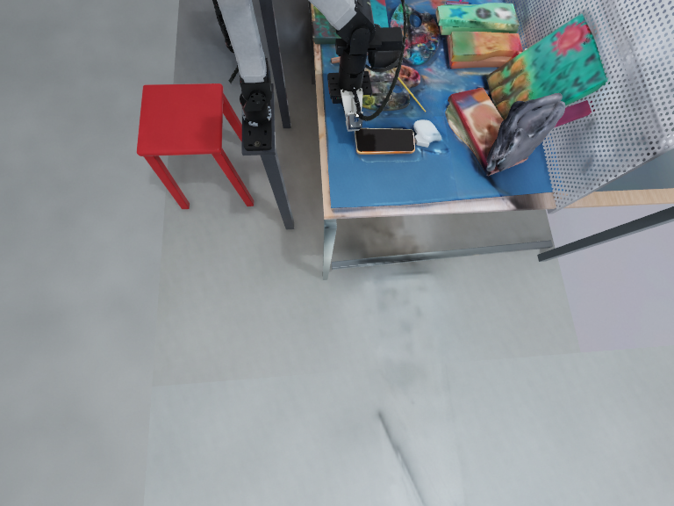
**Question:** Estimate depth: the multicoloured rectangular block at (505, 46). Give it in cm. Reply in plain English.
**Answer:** 86.9 centimetres, roughly.

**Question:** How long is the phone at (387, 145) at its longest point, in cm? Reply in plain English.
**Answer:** 15.3 centimetres end to end.

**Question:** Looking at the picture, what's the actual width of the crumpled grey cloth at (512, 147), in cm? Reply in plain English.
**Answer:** About 10.0 centimetres across.

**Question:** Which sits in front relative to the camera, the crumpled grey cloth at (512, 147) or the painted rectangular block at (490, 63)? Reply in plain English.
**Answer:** That would be the crumpled grey cloth.

